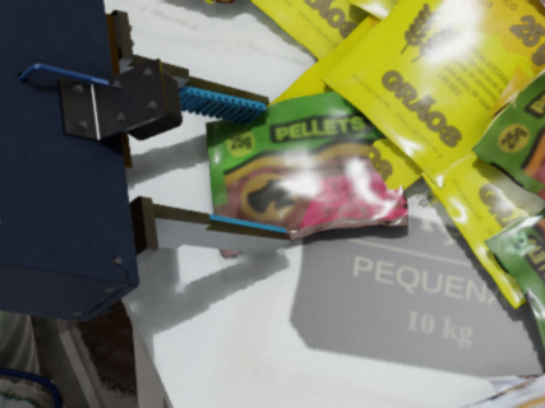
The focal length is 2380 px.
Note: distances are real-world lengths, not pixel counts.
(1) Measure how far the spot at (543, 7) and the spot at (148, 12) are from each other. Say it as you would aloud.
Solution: Nineteen centimetres
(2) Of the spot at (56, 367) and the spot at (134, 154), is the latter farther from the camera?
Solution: No
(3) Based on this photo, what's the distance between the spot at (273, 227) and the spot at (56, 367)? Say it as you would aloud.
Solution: Sixty-seven centimetres
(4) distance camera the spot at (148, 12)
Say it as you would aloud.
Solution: One hundred seventeen centimetres
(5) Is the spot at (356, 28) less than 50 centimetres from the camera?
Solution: No
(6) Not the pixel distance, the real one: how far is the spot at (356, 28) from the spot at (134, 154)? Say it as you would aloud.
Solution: Twelve centimetres
